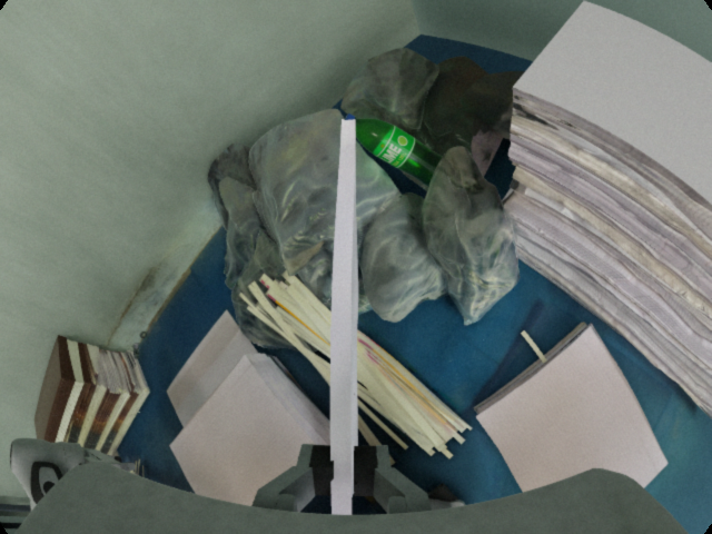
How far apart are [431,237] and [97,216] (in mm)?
895

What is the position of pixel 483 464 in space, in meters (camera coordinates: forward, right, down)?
(0.494, 0.263, 0.408)

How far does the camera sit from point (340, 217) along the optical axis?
14.5 centimetres

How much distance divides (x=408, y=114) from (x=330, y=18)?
22.47 inches

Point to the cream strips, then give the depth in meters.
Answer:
(391, 384), 0.609 meters

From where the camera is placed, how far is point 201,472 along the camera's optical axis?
56.6 cm

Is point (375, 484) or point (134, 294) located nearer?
point (375, 484)

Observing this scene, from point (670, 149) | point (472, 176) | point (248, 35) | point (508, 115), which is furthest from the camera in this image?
point (248, 35)

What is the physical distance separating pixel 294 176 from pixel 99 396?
0.997m

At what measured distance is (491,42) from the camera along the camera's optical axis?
0.879 m

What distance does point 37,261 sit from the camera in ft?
1.735

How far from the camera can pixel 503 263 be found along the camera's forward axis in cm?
48.5

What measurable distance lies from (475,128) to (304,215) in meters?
0.479

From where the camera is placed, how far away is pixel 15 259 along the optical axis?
462 mm

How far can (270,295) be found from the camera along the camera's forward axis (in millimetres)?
706

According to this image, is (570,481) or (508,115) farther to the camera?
(508,115)

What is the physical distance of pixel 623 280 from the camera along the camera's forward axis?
1.165ft

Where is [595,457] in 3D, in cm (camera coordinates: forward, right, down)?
(37.9, 47.5, 37.8)
